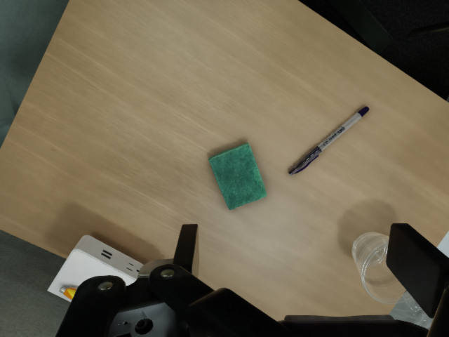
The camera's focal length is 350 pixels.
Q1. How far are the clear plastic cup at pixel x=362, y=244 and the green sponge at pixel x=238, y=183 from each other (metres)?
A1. 0.206 m

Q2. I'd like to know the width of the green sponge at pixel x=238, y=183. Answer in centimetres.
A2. 6.2 cm

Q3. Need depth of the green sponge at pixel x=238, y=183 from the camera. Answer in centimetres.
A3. 49.6 cm

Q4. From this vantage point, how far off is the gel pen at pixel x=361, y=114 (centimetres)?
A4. 49.7 cm

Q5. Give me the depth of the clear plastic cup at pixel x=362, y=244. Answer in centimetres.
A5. 51.9 cm

